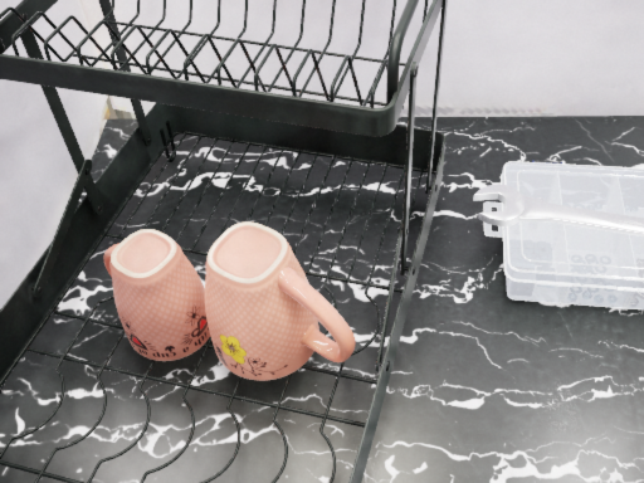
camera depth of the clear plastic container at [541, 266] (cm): 57.3
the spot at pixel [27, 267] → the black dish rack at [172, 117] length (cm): 20.4
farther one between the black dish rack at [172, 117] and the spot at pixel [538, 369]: black dish rack at [172, 117]
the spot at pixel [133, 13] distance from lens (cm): 75.1
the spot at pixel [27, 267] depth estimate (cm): 64.6
